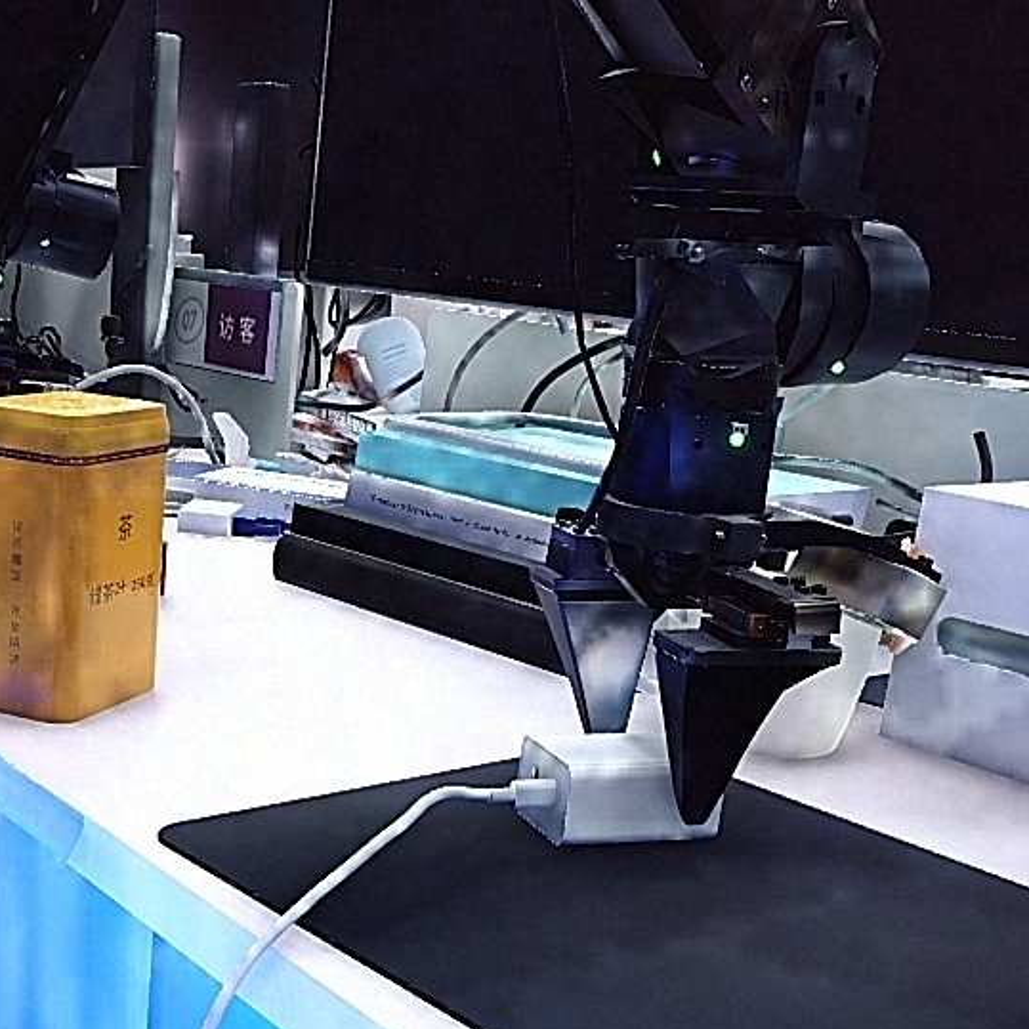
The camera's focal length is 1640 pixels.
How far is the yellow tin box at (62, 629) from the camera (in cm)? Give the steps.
Physical size ≈ 11.3 cm
Opposite edges: (62, 723), (64, 456)
Apparent size = √((64 - 62)² + (723 - 456)²) = 267 px
Depth = focal length · physical size / apparent size = 1640 · 11.3 / 267 = 69.4 cm
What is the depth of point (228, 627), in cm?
89.6
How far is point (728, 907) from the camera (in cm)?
56.1
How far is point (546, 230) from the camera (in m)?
0.96
